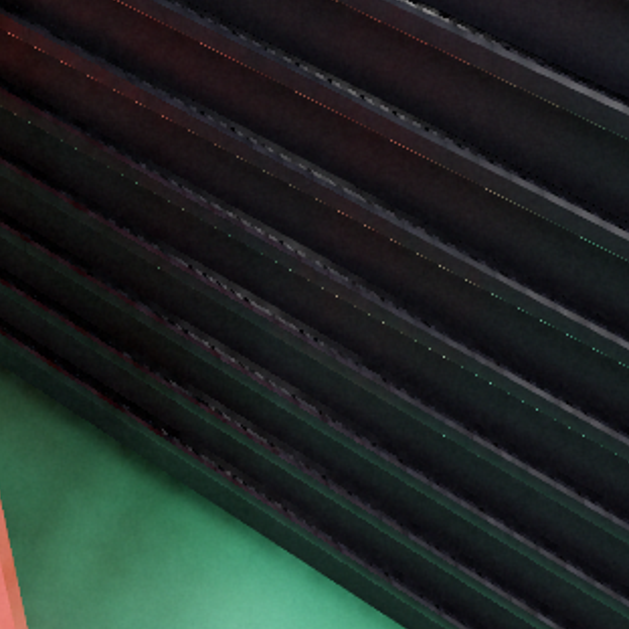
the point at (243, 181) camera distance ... 324 mm.
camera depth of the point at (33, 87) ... 350 mm.
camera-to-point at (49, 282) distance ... 407 mm.
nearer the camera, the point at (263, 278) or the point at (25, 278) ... The point at (263, 278).
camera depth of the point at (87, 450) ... 444 mm.
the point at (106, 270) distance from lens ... 385 mm.
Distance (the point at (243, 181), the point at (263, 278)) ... 33 mm.
